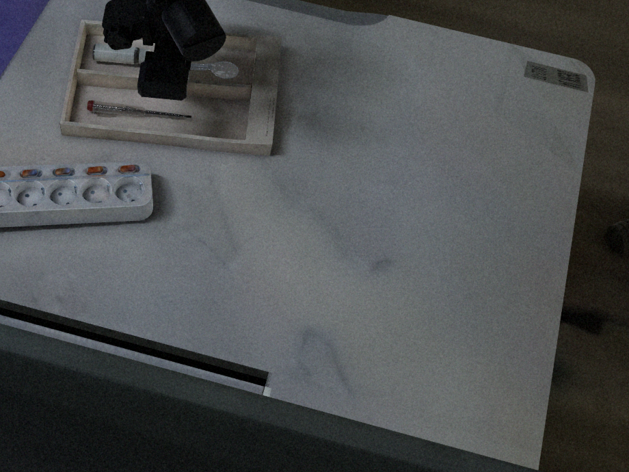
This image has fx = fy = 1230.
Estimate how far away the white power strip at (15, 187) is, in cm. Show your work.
Real span ~ 7.8 cm
Opposite edges: (15, 166), (17, 226)
Apparent span = sqrt((17 - 15)**2 + (226 - 166)**2) = 60 px
Depth = focal length * real span / apparent span = 1230 * 7.8 / 60 = 159.9 cm
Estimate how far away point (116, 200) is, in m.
1.55
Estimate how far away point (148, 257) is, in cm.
155.1
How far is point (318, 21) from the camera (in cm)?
176.6
